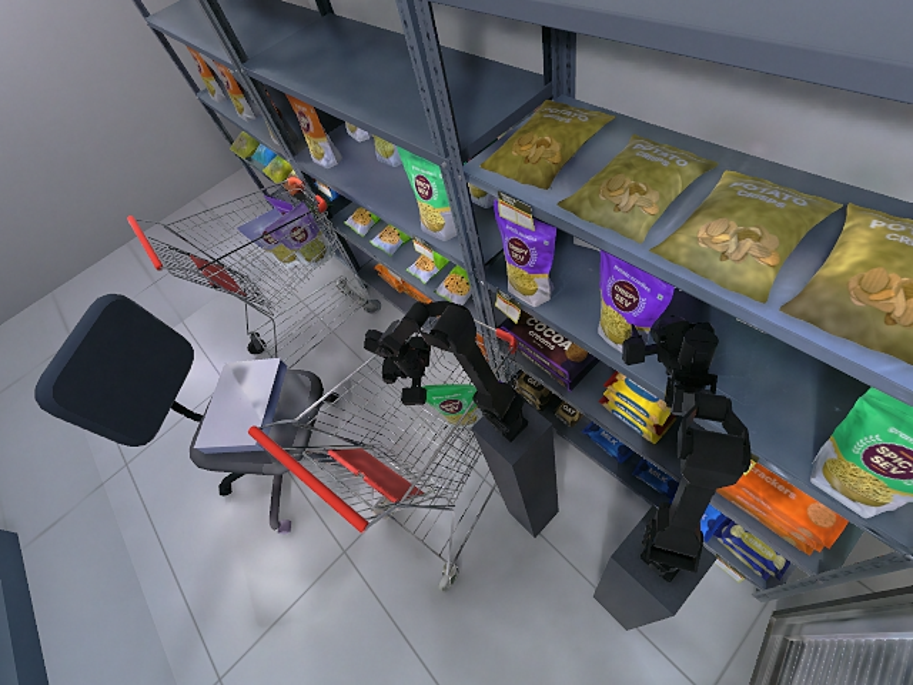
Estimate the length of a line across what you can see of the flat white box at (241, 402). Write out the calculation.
Physical size ≈ 36.8 cm
Edges: (228, 452), (254, 359)
Size in the image = √((254 - 228)² + (452 - 359)²) = 97 px
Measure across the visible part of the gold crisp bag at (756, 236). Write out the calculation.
Physical size ≈ 18.3 cm
Edges: (707, 197), (785, 259)
Size in the image = √((785 - 707)² + (259 - 197)²) = 100 px
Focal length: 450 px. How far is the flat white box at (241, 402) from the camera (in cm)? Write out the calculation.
Depth = focal length · physical size / size in the image = 450 · 36.8 / 97 = 170.7 cm
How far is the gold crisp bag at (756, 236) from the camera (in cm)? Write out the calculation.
Depth = focal length · physical size / size in the image = 450 · 18.3 / 100 = 82.3 cm
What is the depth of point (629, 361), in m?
0.981
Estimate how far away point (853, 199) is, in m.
0.814
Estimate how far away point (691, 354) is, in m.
0.839
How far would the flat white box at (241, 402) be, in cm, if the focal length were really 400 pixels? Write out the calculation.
Depth = focal length · physical size / size in the image = 400 · 36.8 / 97 = 151.8 cm
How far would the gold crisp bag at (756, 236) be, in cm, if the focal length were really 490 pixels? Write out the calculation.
Depth = focal length · physical size / size in the image = 490 · 18.3 / 100 = 89.7 cm
